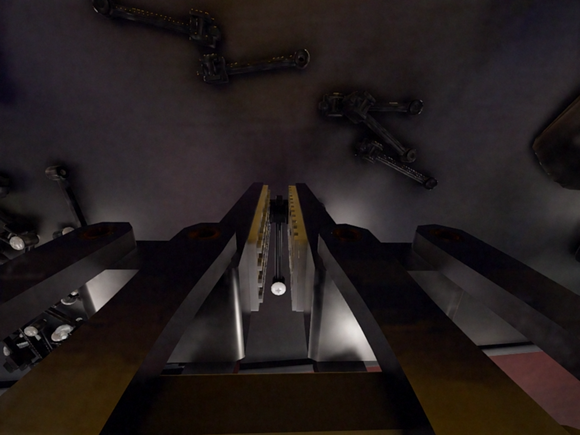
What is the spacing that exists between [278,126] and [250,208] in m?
0.066

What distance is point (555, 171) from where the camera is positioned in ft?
0.428

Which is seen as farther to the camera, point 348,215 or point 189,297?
point 348,215

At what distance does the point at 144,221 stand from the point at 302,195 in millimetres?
104

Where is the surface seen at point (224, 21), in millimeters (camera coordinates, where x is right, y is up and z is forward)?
(-29, 87, 103)

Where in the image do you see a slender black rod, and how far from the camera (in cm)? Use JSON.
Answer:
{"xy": [276, 212], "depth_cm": 10.2}

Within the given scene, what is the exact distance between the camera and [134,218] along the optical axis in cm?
13.7

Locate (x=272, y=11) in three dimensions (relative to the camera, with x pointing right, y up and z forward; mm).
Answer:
(-8, 91, 103)

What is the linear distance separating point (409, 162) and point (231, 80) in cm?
10.3

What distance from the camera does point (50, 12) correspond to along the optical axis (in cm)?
10.0

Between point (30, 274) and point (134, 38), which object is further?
point (134, 38)

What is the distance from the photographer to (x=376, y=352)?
26 millimetres

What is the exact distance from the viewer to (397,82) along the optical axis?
0.115 meters

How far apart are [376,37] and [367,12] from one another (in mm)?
11

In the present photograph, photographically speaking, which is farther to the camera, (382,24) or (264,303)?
(264,303)

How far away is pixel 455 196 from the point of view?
5.44 inches

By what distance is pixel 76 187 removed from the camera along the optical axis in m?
0.129

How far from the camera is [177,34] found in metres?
0.104
